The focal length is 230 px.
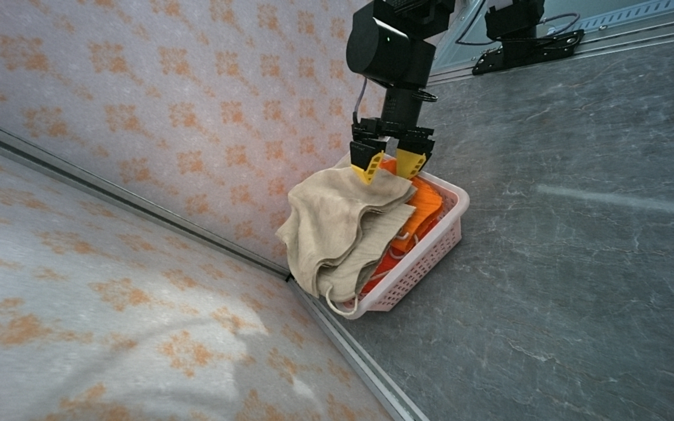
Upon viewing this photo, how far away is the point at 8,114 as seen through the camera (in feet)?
1.135

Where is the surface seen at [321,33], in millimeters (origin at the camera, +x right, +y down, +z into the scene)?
(-38, -449, 583)

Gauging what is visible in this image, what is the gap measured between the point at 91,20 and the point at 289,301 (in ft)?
2.019

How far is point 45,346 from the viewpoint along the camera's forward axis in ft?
0.506

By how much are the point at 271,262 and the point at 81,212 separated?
393 mm

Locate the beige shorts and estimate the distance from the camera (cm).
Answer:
[329,247], 40.4 cm

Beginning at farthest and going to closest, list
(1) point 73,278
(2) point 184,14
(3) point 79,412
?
(2) point 184,14 > (1) point 73,278 > (3) point 79,412

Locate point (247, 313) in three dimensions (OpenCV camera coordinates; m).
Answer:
(-0.143, 0.164, 0.365)

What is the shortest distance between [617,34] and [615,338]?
22.01 inches

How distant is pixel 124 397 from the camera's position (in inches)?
6.13

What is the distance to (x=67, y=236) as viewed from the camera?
0.267 metres

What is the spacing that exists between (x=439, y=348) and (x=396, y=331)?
0.234ft

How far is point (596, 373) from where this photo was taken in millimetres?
247

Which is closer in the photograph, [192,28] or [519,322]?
[519,322]

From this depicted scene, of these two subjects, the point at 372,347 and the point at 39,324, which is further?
the point at 372,347

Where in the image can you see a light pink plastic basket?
(380, 294)

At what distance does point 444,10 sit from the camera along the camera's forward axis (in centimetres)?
28.9

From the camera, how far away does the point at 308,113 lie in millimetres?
619

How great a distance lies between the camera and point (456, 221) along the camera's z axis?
0.361 meters
